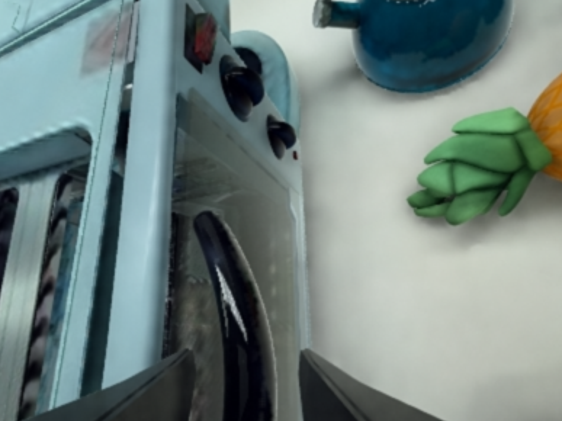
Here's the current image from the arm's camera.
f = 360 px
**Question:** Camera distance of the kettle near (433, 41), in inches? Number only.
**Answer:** 10.6

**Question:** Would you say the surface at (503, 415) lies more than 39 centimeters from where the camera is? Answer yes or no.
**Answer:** No.

